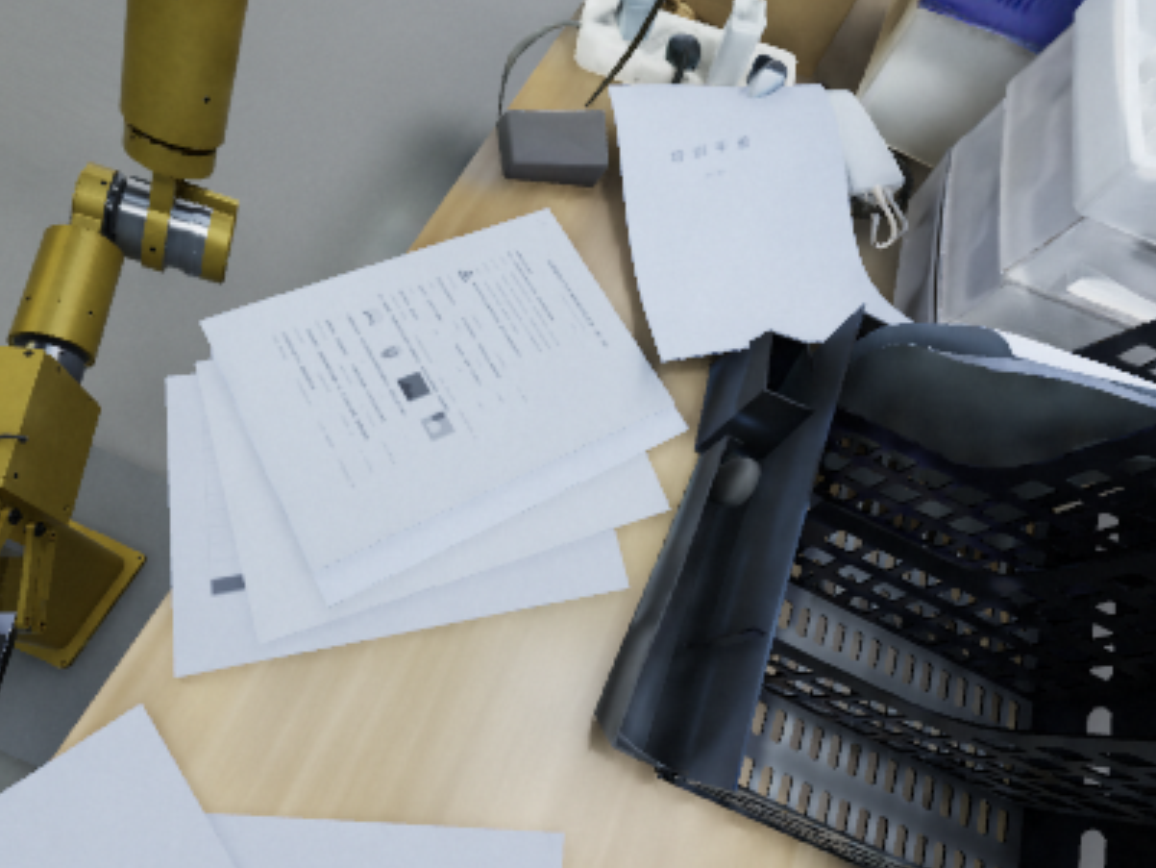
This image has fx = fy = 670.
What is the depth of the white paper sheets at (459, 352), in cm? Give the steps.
True size ≈ 29.5 cm
Edges: (257, 446), (599, 288)
Apparent size = √((599 − 257)² + (446 − 288)²) = 377 px
Depth = focal length × true size / apparent size = 670 × 29.5 / 377 = 52.4 cm
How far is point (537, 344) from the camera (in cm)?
53.7
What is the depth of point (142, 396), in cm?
121.6
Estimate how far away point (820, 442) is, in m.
0.41
